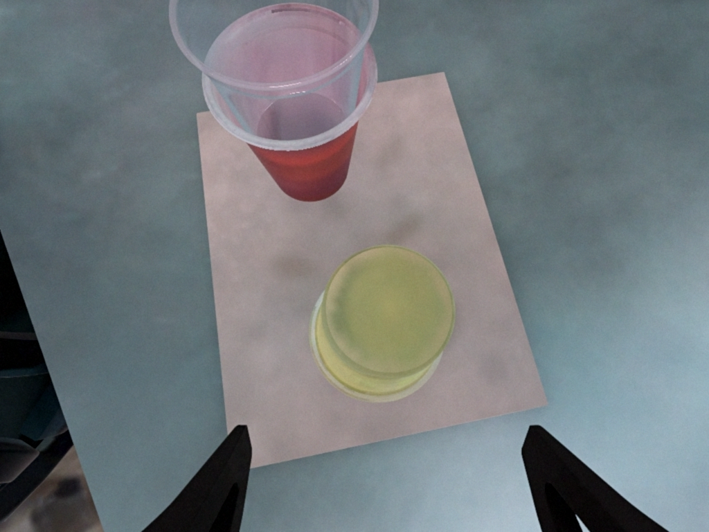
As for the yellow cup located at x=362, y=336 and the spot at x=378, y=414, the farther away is the spot at x=378, y=414.
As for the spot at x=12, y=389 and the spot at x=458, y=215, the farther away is the spot at x=12, y=389.
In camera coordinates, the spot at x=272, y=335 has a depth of 211 millimeters.
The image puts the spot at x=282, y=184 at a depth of 211 millimeters.
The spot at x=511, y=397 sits 202 millimeters from the camera.
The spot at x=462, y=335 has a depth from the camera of 211 millimeters.
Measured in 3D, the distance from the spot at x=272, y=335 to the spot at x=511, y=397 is 134 millimeters.
